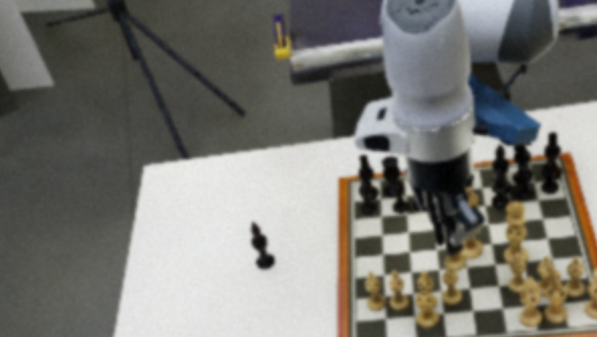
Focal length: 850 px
Query: So how far away from us is pixel (220, 241) in this picture in feet?
Result: 4.5
Query: In this image, is pixel (404, 307) over 2ft away from the camera? (Y/N)
Result: Y
Query: In terms of distance to the camera, which is greater: pixel (563, 214) or pixel (239, 180)?
Result: pixel (239, 180)
